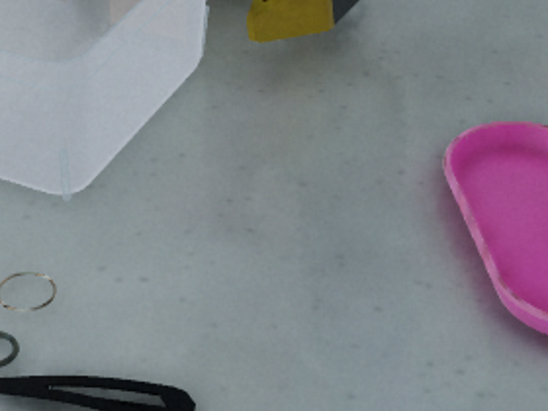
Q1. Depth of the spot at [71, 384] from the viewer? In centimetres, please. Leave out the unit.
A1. 43.3

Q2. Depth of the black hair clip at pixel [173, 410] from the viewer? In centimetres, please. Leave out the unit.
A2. 43.0

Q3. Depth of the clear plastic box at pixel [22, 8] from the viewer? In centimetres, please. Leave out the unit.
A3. 56.0

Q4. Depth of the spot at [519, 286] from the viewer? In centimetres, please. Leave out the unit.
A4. 48.3

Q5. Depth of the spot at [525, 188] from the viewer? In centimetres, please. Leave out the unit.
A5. 52.9

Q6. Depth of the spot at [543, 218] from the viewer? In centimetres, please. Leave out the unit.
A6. 51.5

